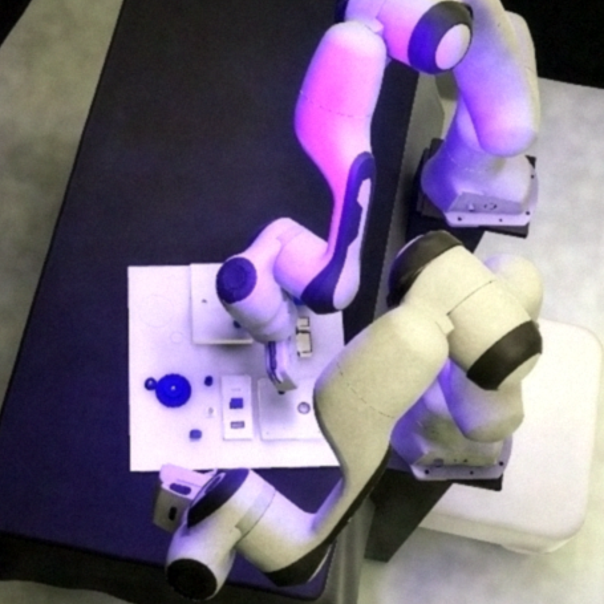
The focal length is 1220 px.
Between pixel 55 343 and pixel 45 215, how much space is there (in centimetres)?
98.9

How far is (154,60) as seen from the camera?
240.0cm

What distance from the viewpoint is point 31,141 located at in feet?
10.326

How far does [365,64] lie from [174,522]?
0.690 m

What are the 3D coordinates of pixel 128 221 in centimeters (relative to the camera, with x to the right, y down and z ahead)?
(-32.0, -14.9, 225.5)

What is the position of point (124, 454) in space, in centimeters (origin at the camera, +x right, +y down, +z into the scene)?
(-30.4, 26.1, 207.6)

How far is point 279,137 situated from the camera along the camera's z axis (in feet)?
7.742

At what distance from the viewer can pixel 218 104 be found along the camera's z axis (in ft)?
7.793

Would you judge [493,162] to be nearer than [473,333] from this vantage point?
No

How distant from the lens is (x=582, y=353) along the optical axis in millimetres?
2818

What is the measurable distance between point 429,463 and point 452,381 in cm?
38.0

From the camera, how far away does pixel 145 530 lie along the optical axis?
202.5 centimetres

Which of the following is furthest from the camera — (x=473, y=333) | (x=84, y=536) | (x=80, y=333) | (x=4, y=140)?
(x=4, y=140)

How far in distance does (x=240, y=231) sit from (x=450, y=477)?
59.2 centimetres

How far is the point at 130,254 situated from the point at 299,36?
58.2 cm

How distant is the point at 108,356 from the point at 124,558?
0.360m

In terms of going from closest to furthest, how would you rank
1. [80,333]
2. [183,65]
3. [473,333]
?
[473,333], [80,333], [183,65]

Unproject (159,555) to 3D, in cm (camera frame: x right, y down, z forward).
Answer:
(-23.6, 42.1, 201.1)

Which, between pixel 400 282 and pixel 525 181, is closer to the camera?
pixel 400 282

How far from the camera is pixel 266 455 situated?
2.095 m

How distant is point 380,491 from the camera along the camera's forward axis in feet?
7.518

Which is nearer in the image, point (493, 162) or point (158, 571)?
point (158, 571)

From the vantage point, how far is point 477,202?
2280mm
